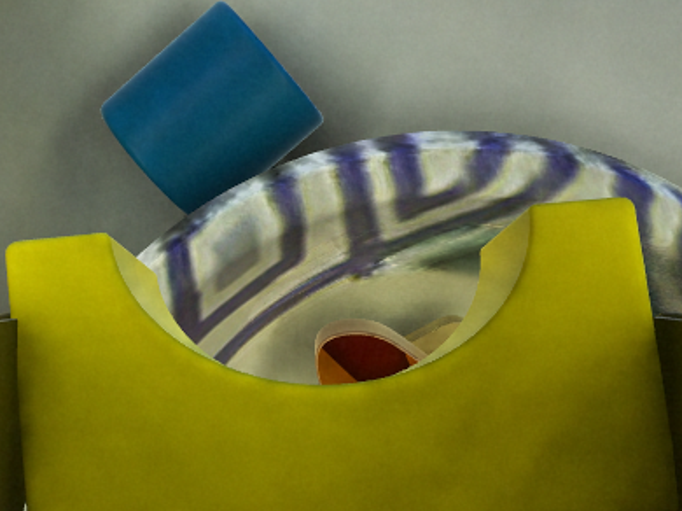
How far away along the pointing direction is the small blue block at pixel x=207, y=132 from the gripper fingertips? Give it in metres. Digits only.
Answer:
0.07
To grab the small blue block at pixel x=207, y=132, do I steer left or right?
Answer:
left
